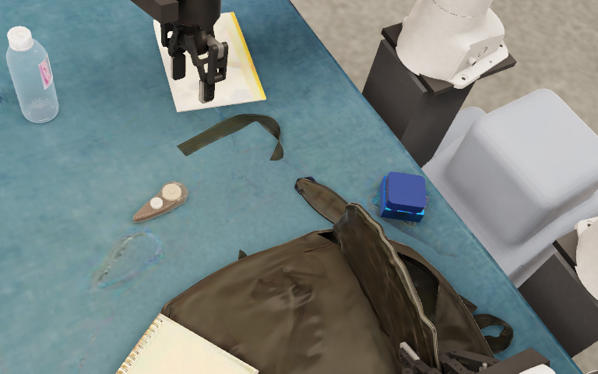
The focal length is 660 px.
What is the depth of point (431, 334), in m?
0.745
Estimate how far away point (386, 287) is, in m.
0.808
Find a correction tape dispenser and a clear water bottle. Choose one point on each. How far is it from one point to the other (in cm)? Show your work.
Correction tape dispenser: pixel (173, 192), depth: about 97.1 cm
Clear water bottle: pixel (40, 104), depth: about 98.0 cm
Gap in the image plane: about 23.8 cm
Depth gap = 98.0 - 97.1 = 0.9 cm
Distance = sqrt(gap in the image plane^2 + depth gap^2) = sqrt(23.8^2 + 0.9^2) = 23.8 cm
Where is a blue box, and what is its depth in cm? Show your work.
Location: (409, 188)
Edges: (399, 219), (406, 173)
Size in the image = sqrt((406 - 399)^2 + (219 - 173)^2) = 47 px
True size: about 7.3 cm
Depth = focal length * true size / size in the image = 660 * 7.3 / 47 = 102.5 cm
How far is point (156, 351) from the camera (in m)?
0.831
